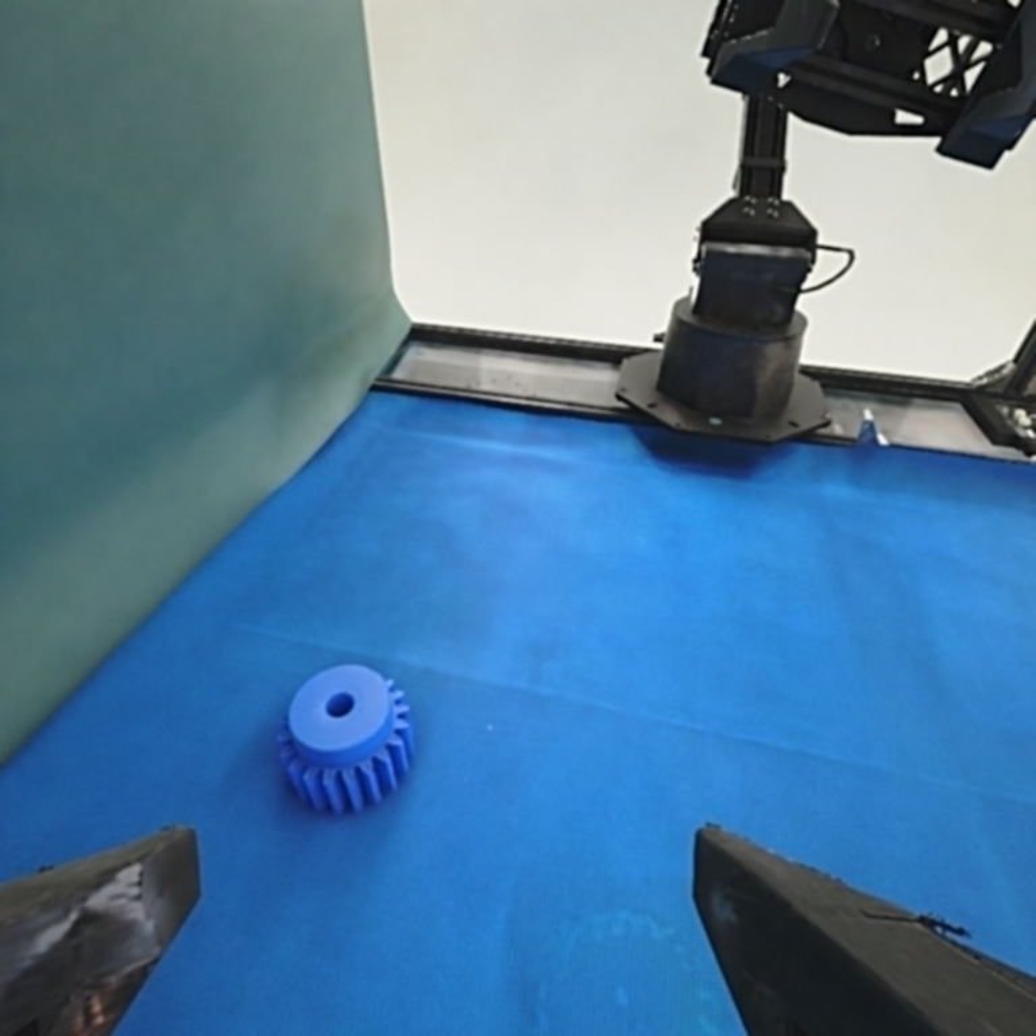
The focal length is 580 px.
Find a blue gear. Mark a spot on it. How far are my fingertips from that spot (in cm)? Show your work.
Where the fingertips would meet: pixel (446, 845), depth ≈ 8.8 cm
Blue gear: pixel (344, 758), depth ≈ 27.8 cm
Forward = object depth - fingertip depth = 27.8 - 8.8 = 19.0 cm
Right of the fingertips ≈ -7.2 cm
Down from the fingertips ≈ 6.5 cm
Total distance = √(forward² + right² + down²) = √(19.0² + (-7.2)² + 6.5²) = 21.3 cm
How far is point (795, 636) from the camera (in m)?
0.392
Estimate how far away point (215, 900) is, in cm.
26.4
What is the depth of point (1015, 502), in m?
0.514
